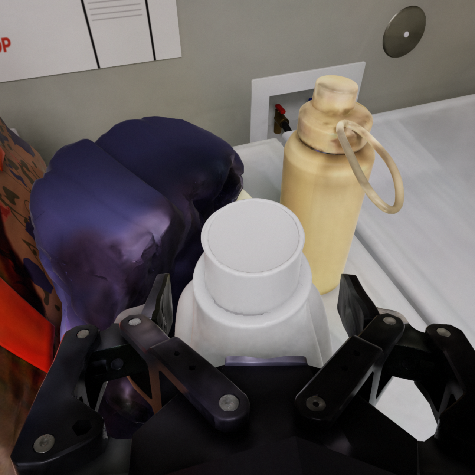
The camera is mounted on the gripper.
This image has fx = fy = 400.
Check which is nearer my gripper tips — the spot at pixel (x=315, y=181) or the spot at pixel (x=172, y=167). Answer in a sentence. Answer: The spot at pixel (x=315, y=181), it's closer.
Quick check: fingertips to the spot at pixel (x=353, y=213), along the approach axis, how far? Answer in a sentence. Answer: The spot at pixel (x=353, y=213) is 0.203 m ahead.
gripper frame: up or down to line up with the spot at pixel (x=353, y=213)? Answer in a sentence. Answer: Move the gripper down.
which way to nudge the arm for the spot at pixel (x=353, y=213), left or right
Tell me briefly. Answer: From what I can see, right.
